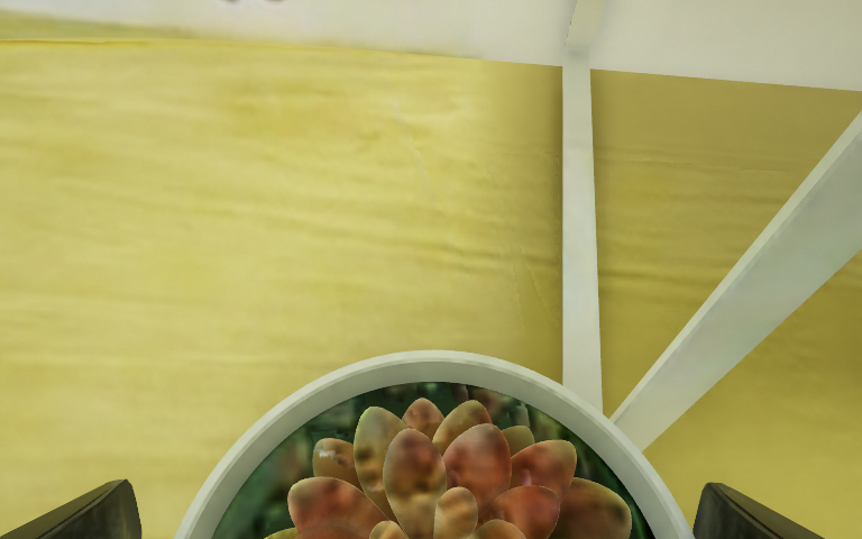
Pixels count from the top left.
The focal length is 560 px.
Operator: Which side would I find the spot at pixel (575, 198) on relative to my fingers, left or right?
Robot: Right.
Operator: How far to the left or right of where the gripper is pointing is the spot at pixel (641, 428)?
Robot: Right: 51mm.
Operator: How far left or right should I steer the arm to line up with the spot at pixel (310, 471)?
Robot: Left: 22mm.
